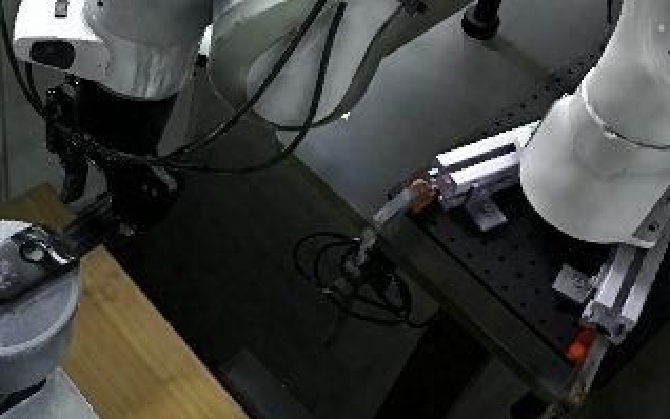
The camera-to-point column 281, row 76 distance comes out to 60.3 centimetres.
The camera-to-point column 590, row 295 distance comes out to 106.4 centimetres.
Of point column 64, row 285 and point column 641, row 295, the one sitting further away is point column 641, row 295.
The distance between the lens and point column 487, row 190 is 111.8 centimetres.
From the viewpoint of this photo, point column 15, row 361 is 80.6 centimetres away.
